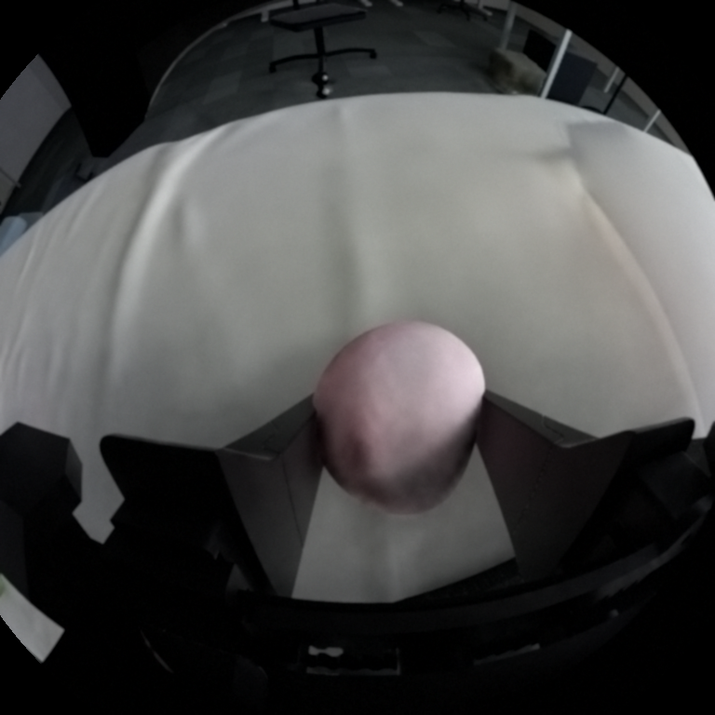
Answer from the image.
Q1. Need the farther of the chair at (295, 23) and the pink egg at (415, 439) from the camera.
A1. The chair.

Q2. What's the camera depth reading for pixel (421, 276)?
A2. 16.2 cm.

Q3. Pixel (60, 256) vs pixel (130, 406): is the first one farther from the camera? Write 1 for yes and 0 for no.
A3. 1

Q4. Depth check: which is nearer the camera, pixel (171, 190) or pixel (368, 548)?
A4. Pixel (368, 548).

